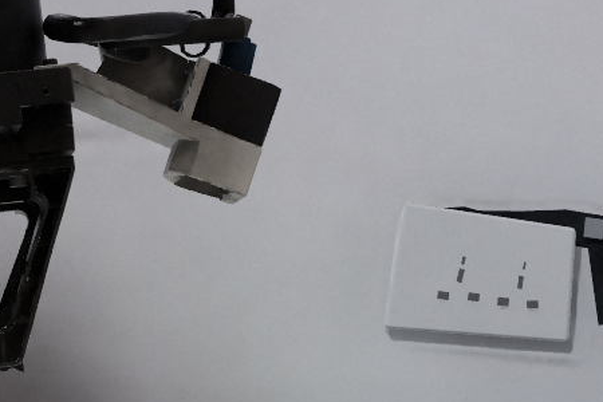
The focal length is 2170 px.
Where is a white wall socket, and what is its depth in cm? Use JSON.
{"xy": [493, 265], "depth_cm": 132.8}
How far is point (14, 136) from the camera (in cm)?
78.8
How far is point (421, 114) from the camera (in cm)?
133.9
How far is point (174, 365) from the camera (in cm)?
132.5
